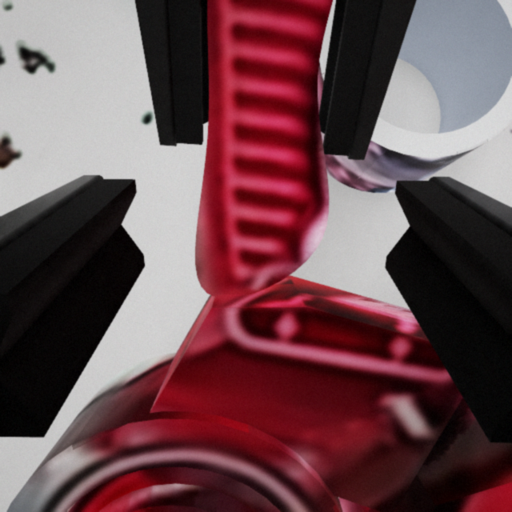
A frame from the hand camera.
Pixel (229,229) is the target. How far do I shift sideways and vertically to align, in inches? left 0.4 in; down 0.4 in
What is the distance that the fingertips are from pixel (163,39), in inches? 2.0 in
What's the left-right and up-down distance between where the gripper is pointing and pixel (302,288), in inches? right 0.5 in; down 1.2 in
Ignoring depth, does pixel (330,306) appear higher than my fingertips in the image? no
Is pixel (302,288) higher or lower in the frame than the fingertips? lower
